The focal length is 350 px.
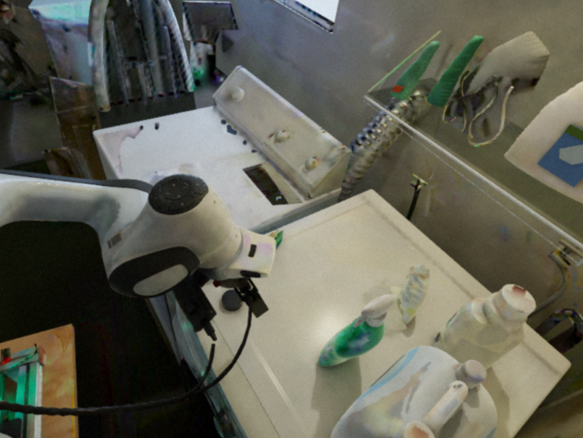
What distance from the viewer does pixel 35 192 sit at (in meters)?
0.411

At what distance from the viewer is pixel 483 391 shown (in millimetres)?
531

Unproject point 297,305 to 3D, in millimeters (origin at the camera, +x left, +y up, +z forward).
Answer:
(-15, -206, 828)

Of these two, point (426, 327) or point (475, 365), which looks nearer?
point (475, 365)

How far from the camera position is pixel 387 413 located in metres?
0.486

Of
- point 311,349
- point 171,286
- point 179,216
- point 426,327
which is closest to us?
point 179,216

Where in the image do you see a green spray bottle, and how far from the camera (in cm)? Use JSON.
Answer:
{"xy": [352, 337], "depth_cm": 63.8}

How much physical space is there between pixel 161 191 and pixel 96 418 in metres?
1.436

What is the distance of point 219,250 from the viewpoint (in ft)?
1.597

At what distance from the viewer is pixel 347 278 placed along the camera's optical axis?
2.956ft

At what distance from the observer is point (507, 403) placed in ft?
2.390

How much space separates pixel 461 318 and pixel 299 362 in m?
0.344

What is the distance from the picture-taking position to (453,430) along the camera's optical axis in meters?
0.472

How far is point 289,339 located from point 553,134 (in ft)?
2.363

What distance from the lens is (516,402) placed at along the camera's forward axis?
0.732 m

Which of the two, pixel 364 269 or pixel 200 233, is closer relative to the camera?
pixel 200 233

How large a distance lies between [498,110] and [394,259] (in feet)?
1.472

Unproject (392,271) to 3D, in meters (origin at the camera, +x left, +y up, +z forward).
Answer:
(-0.273, -0.142, 0.934)
